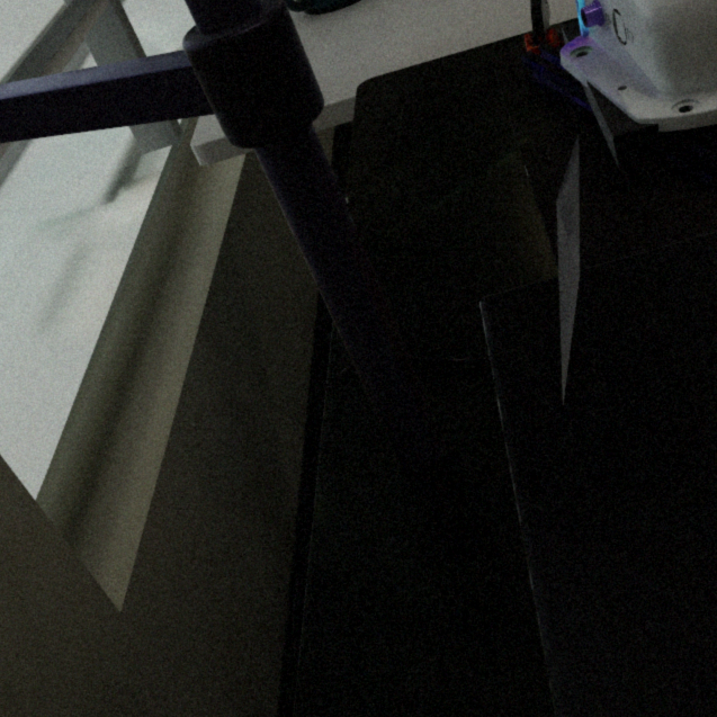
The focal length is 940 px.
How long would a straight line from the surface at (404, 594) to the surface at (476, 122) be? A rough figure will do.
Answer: 18 inches
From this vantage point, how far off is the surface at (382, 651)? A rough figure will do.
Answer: 16 inches
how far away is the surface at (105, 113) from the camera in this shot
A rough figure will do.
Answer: 16 inches
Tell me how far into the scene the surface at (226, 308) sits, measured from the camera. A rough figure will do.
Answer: 57 inches
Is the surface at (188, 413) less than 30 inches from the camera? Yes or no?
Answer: no
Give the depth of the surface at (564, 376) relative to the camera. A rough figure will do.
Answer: 14 inches
